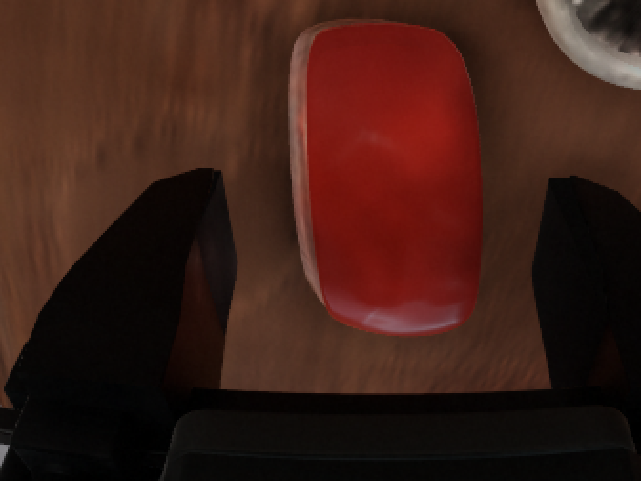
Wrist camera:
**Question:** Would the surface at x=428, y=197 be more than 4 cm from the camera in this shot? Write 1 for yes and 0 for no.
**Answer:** 1

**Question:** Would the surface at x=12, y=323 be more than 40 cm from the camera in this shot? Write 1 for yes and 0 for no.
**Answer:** 0

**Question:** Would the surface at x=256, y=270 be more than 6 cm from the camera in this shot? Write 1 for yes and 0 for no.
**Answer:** 1

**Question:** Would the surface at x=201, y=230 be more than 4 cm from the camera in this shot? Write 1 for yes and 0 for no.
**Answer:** 1

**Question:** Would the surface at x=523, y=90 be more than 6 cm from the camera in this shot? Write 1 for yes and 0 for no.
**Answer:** 1

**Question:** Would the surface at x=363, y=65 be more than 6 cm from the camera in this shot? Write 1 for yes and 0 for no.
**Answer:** 1

